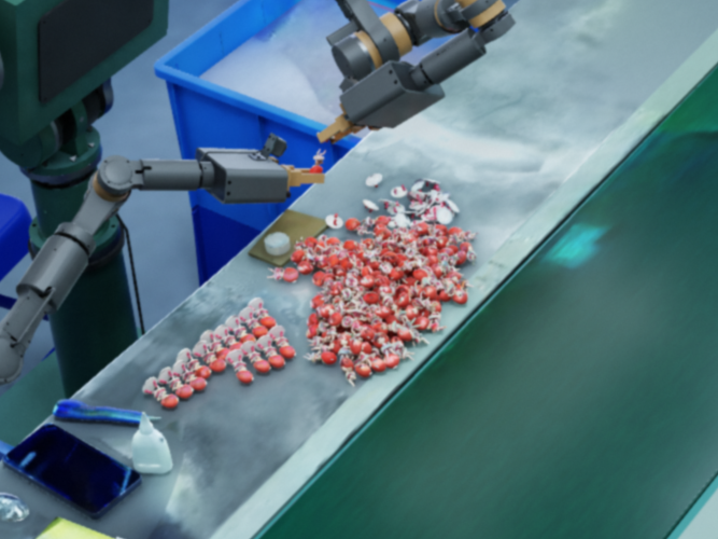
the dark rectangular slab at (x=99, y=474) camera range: 2.7 m
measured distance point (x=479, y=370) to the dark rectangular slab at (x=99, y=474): 0.5 m
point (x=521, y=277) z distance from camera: 3.0 m
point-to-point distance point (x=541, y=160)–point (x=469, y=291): 0.3 m
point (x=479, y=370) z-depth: 2.9 m
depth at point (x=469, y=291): 3.0 m
